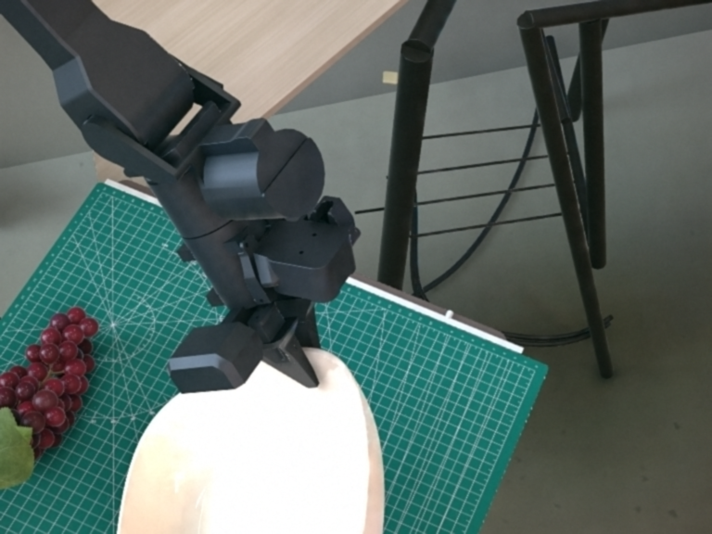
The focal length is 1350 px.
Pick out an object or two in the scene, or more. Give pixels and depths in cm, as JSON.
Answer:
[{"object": "red grapes", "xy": [53, 403], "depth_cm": 107.4}]

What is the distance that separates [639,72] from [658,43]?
0.083 m

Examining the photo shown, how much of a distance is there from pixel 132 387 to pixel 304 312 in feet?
0.769

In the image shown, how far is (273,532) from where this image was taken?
3.296 ft

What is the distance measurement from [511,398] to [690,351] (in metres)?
0.963

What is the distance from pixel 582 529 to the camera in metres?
1.881

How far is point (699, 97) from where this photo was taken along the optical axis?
2328mm

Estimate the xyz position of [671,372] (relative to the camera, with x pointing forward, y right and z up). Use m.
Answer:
(2.027, 0.474, -0.158)

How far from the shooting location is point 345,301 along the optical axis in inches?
47.43

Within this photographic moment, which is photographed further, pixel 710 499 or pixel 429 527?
pixel 710 499

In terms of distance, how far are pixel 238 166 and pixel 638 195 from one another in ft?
4.773

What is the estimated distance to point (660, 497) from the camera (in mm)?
1914

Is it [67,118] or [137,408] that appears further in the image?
[67,118]

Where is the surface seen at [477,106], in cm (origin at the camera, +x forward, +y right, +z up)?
(229.1, 20.7, 27.3)

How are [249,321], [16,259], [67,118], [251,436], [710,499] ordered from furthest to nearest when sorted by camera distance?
1. [67,118]
2. [16,259]
3. [710,499]
4. [251,436]
5. [249,321]

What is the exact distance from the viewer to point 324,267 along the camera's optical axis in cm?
90.1

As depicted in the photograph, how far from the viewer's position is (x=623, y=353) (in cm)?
204.0

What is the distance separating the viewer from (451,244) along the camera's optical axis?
2.132 metres
